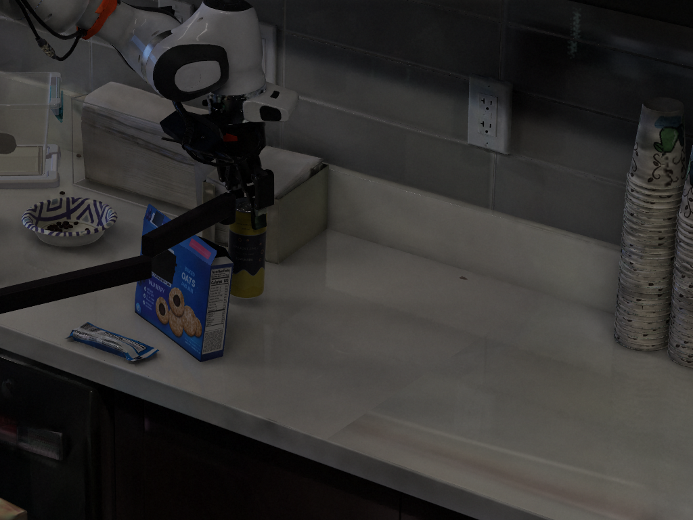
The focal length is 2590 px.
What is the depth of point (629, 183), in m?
3.74
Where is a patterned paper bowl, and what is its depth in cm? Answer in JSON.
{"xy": [35, 217], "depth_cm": 414.7}
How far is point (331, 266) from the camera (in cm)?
405.9
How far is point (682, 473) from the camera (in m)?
3.48
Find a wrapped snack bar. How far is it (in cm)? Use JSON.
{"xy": [95, 334], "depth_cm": 377.7}
